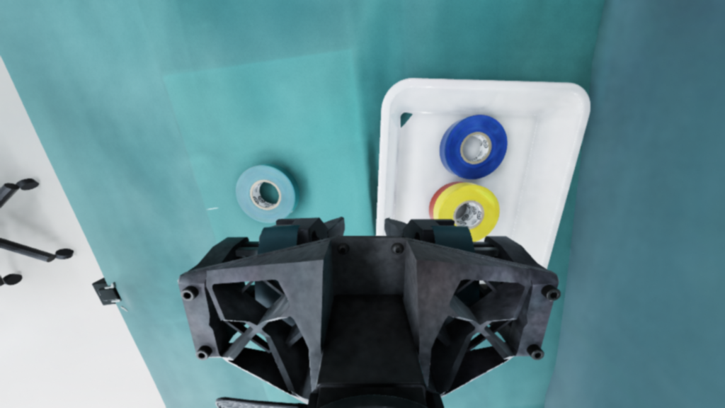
> Determine the vertical component, in the gripper camera image, of the teal tape roll located at (x=247, y=180)'s offset from the gripper's pointing line. Give it in centimetres.
2.9 cm up
> What's the remaining forward stroke to the yellow tape roll located at (x=443, y=205) in centimetres?
6.7 cm
> How much approach distance remains between the fingertips and the blue tape roll located at (x=488, y=159) in centimetres?
8.6 cm
> At what distance from the camera does the teal tape roll located at (x=247, y=180) appear in centimetres?
25.7 cm
> Left or right: where is the yellow tape roll located at (x=443, y=205) relative to the jaws?
right
> The surface at (x=664, y=277): how far in front of the fingers, along the direction the hand points in centimetres?
2.6 cm
